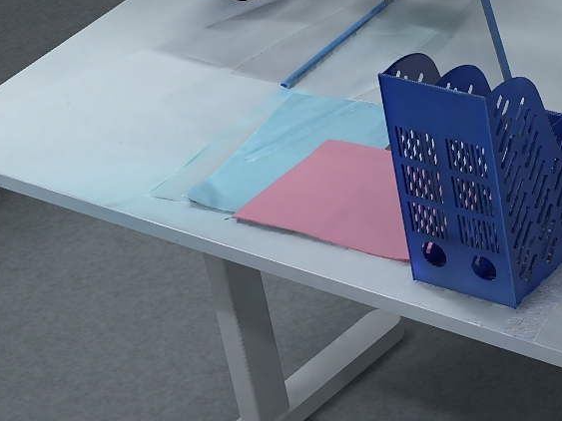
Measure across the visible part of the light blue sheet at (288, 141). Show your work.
True size ≈ 27.4 cm
Edge pixels: (210, 175), (379, 103)
Apparent size = √((379 - 210)² + (175 - 103)²) = 184 px
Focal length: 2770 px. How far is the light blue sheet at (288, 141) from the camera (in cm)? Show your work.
Depth = focal length · true size / apparent size = 2770 · 27.4 / 184 = 412.5 cm
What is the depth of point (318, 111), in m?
4.016
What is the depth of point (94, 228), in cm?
531.8
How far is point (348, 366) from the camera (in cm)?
472.4
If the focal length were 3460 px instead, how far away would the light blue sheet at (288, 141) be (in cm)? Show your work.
Depth = focal length · true size / apparent size = 3460 · 27.4 / 184 = 515.2 cm
